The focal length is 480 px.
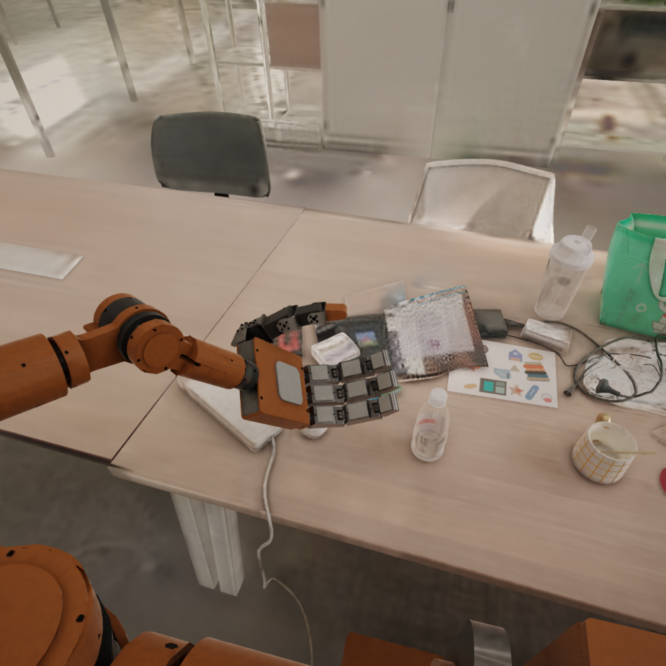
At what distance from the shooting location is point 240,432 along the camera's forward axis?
929mm

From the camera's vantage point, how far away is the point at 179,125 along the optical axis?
6.257 feet

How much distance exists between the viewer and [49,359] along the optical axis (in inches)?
19.00

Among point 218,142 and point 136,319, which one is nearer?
point 136,319

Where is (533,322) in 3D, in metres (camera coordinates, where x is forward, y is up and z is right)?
(1.143, 0.026, 0.480)

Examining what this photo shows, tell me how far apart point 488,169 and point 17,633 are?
5.027 ft

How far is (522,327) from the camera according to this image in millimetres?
1142

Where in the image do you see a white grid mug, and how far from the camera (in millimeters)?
[591,444], 843 millimeters

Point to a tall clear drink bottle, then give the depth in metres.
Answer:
(555,283), 1.095 metres

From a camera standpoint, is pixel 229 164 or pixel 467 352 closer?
pixel 467 352

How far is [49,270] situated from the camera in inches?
53.46

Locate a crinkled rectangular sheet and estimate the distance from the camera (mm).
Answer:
(423, 321), 1142 mm

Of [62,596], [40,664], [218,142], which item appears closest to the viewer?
[40,664]

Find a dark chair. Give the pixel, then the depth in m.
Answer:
(193, 152), 1.949 m

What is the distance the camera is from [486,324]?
1135 mm

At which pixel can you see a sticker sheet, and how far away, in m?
[538,386], 1.029 m

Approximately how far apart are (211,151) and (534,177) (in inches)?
49.45

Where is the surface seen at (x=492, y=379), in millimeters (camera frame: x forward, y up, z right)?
(1046, -102, 349)

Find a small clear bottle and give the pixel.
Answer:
(425, 428)

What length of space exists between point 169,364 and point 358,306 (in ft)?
2.334

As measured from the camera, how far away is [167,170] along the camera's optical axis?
1.961m

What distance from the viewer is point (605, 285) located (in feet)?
3.682

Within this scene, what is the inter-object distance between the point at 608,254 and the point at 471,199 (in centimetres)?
52.3
